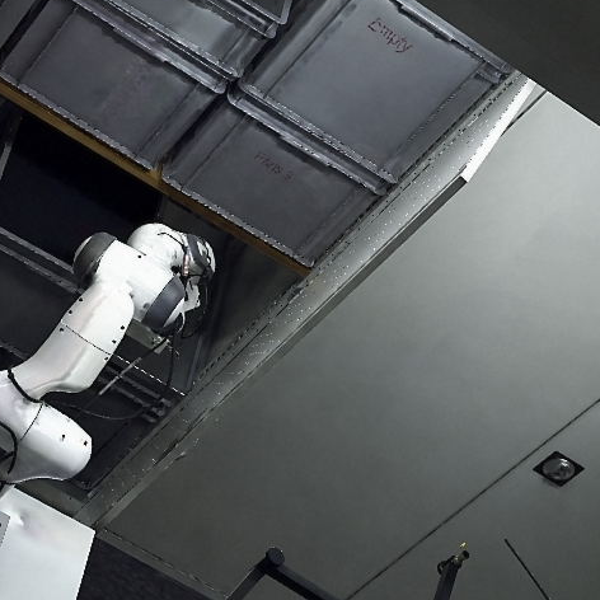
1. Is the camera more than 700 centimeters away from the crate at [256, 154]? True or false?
false
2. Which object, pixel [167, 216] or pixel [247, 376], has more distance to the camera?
pixel [167, 216]
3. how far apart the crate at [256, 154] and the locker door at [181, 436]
62 centimeters
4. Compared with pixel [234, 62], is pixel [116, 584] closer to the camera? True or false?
false
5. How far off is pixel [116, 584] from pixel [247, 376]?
140 centimeters
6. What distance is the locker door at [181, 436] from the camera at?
389 centimeters
